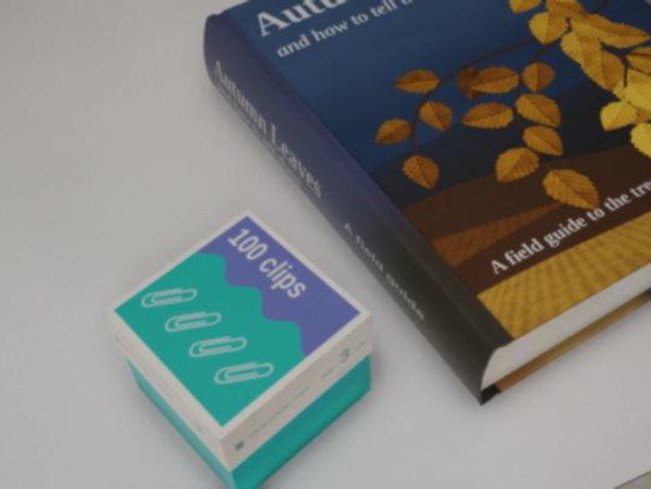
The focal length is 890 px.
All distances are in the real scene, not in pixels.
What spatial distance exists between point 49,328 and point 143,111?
142 mm

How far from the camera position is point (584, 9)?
0.452m

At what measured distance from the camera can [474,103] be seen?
1.356 feet

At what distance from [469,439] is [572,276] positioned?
7.5 cm

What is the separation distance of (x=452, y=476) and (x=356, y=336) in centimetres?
6.9

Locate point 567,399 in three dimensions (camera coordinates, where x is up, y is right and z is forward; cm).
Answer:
(-6.2, 9.8, 36.4)

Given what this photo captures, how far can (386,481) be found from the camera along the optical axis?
13.60 inches

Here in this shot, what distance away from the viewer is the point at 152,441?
0.361 m

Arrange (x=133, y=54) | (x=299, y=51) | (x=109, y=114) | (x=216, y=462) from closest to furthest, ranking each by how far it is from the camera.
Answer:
(x=216, y=462) → (x=299, y=51) → (x=109, y=114) → (x=133, y=54)

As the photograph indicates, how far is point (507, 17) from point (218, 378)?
248mm

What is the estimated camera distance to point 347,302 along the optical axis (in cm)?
33.0

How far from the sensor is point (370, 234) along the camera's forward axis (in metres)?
0.382

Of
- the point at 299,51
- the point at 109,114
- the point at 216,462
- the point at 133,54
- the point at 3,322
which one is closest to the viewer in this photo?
the point at 216,462

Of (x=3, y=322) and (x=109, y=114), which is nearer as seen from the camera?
(x=3, y=322)

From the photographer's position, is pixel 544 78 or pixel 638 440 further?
pixel 544 78

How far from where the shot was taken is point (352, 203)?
0.388 m

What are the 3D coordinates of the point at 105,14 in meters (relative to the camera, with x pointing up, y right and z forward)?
(0.140, -0.134, 0.543)

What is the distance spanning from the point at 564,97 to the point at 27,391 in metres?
0.272

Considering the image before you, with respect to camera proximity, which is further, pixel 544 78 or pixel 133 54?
pixel 133 54

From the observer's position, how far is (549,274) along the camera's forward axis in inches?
13.86

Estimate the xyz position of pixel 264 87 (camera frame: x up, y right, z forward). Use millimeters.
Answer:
(75, -29, 429)

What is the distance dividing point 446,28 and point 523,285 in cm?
15.8

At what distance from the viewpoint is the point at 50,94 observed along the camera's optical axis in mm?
499
